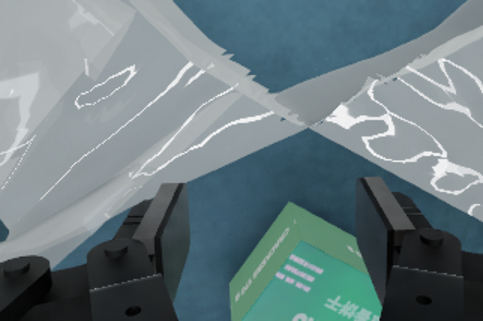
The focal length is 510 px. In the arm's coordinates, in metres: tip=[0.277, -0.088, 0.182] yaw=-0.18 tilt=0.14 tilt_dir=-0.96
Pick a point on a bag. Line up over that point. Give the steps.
Bag: at (39, 110)
Where the gripper would land: (245, 99)
Gap right in the picture ~ -0.100 m
Gap up in the picture ~ 0.000 m
Picture right, in the arm's axes = (cos(yaw), sin(yaw)) = (cos(-0.18), sin(-0.18)) = (0.984, -0.179)
Picture up, in the arm's axes = (-sin(yaw), cos(yaw)) = (0.179, 0.984)
Move = gap right * picture right + gap up * picture up = -0.100 * (0.984, -0.179) + 0.000 * (0.179, 0.984) = (-0.098, 0.018) m
New position = tip + move = (0.277, -0.088) + (-0.098, 0.018) = (0.179, -0.070) m
Length of the move = sqrt((-0.098)**2 + 0.018**2) = 0.100 m
Already lined up (within 0.02 m)? 0.100 >= 0.02, so no
